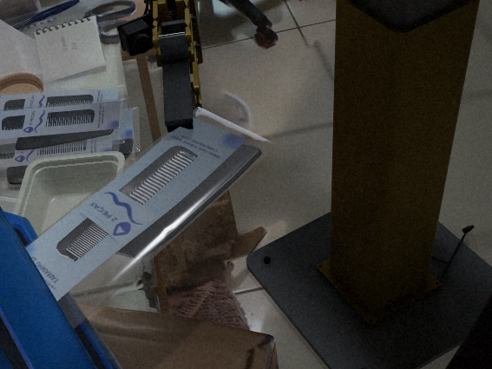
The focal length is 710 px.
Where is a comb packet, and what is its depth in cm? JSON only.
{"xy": [186, 173], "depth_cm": 51.8}
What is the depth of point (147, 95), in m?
1.368
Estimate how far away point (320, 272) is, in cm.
163.7
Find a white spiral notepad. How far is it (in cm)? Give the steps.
Position in the image: (78, 54)
Edges: (39, 56), (101, 40)
Size in the image = sqrt((101 - 39)^2 + (56 - 40)^2) = 64 px
True size: about 9.9 cm
Depth = focal length * true size / size in the image = 710 * 9.9 / 64 = 109.8 cm
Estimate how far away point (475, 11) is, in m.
1.070
